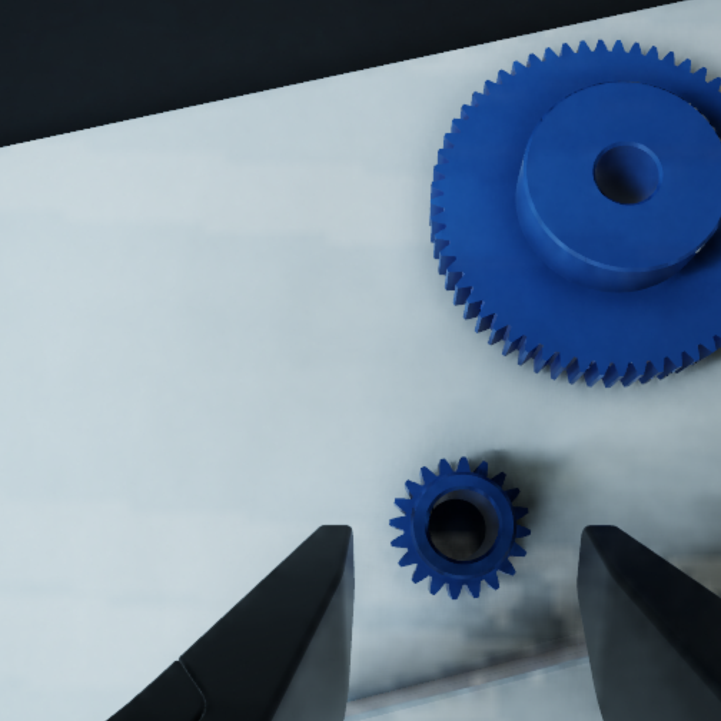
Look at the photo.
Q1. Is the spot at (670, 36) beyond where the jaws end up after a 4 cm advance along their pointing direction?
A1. yep

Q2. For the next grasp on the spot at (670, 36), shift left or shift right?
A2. right

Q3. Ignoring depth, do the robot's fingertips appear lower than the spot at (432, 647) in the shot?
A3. nope

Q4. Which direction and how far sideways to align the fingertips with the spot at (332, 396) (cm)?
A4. 2 cm to the left

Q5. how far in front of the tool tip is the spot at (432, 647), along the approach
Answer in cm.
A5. 2 cm

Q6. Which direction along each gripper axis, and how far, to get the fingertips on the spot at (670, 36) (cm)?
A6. 4 cm to the right, 6 cm up, 8 cm forward

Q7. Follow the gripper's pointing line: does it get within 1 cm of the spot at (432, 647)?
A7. nope

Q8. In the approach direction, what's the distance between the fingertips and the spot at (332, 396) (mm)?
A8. 42 mm

